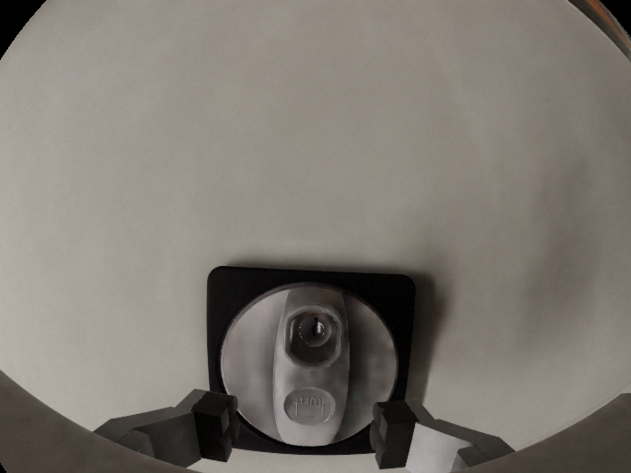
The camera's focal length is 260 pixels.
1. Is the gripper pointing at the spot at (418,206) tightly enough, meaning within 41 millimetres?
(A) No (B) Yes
(A) No
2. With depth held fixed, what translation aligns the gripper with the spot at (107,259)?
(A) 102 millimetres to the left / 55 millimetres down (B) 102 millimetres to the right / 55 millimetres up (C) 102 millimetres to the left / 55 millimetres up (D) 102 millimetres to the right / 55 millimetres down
(C) 102 millimetres to the left / 55 millimetres up
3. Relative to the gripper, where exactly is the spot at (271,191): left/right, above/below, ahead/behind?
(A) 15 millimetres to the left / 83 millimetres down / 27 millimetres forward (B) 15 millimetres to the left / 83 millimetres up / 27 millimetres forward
(B) 15 millimetres to the left / 83 millimetres up / 27 millimetres forward
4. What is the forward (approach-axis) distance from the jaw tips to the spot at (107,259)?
25 millimetres
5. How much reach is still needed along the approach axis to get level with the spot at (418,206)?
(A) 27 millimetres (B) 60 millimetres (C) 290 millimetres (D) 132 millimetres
(A) 27 millimetres
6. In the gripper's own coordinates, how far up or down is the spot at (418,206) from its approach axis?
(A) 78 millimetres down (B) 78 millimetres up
(B) 78 millimetres up
